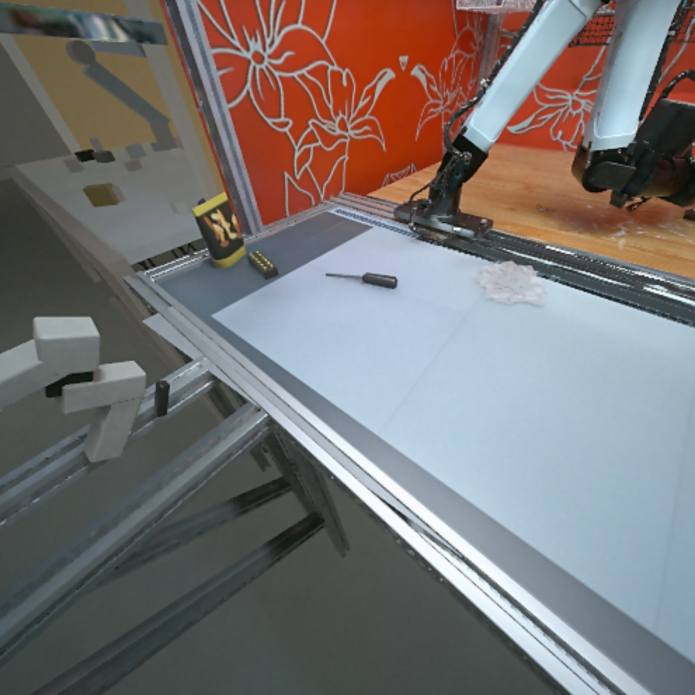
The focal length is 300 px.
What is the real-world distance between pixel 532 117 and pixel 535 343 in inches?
43.05

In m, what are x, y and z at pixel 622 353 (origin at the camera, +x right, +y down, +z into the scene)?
(0.331, 0.006, 0.316)

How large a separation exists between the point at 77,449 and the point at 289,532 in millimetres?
368

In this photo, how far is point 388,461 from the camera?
0.882ft

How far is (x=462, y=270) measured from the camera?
1.531 feet

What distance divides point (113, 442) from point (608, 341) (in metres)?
0.540

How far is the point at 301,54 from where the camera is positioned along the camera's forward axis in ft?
1.810

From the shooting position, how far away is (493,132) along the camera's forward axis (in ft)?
1.427

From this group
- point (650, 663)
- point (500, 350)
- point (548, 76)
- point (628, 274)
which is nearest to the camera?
point (650, 663)

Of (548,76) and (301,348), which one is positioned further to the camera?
(548,76)

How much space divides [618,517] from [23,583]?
1.449 feet

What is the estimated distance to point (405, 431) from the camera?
0.938 feet

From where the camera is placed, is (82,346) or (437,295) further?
(437,295)

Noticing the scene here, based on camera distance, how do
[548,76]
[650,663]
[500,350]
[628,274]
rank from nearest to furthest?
[650,663] < [500,350] < [628,274] < [548,76]

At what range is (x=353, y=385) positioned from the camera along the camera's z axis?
1.088ft

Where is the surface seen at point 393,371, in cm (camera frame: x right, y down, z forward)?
(6.1, 2.6, 33.8)

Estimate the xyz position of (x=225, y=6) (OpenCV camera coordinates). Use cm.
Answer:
(-17.9, -52.9, 45.3)

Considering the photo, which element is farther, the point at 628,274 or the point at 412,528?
the point at 628,274

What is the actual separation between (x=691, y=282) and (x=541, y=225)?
0.256 m

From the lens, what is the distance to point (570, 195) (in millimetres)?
649

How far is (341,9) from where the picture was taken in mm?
559

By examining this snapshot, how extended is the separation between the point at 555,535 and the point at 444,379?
0.158 meters

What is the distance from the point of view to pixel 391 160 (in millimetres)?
848
